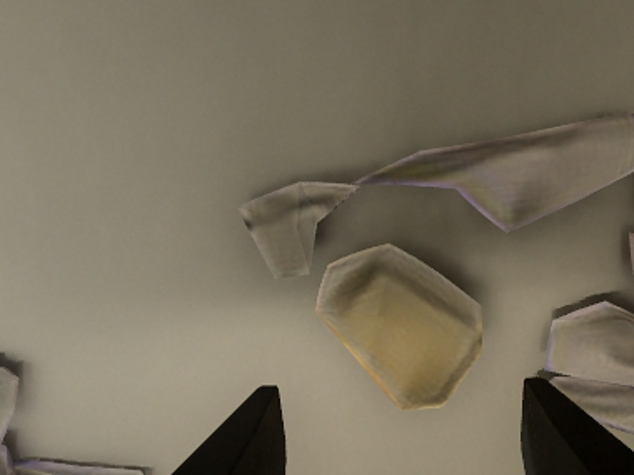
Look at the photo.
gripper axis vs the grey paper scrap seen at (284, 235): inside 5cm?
Yes.
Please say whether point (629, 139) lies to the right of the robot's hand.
Yes.
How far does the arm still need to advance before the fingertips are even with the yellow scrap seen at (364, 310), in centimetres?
About 2cm.
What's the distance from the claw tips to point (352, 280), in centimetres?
About 3cm.
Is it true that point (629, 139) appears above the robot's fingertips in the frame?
Yes.
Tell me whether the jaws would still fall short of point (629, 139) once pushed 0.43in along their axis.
Yes.
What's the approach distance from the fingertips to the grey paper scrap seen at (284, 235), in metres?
About 0.02m.
